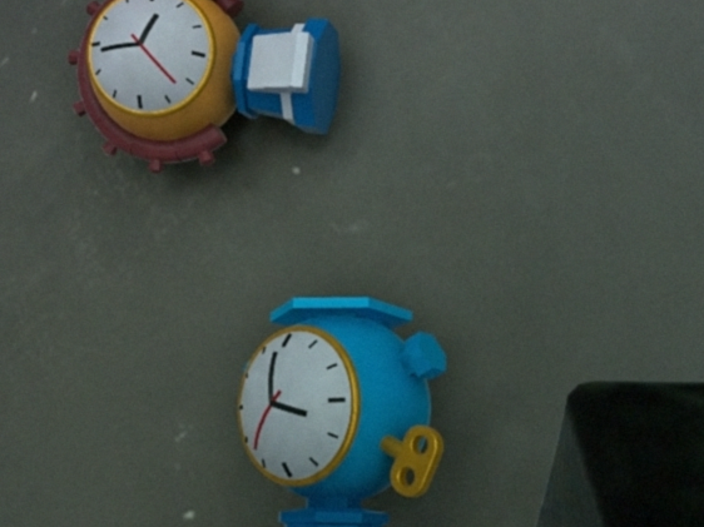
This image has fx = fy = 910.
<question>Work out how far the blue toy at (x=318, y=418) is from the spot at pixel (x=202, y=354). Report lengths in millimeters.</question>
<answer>62</answer>
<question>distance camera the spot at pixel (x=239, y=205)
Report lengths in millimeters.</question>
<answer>186</answer>
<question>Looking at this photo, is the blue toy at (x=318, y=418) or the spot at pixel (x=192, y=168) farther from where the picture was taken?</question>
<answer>spot at pixel (x=192, y=168)</answer>
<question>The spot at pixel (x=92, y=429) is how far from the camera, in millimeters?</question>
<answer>197</answer>
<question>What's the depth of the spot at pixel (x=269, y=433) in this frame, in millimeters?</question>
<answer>135</answer>
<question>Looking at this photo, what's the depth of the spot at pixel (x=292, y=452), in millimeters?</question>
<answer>133</answer>
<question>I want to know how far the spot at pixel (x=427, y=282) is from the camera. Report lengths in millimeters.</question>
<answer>170</answer>
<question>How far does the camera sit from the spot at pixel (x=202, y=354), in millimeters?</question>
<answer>188</answer>
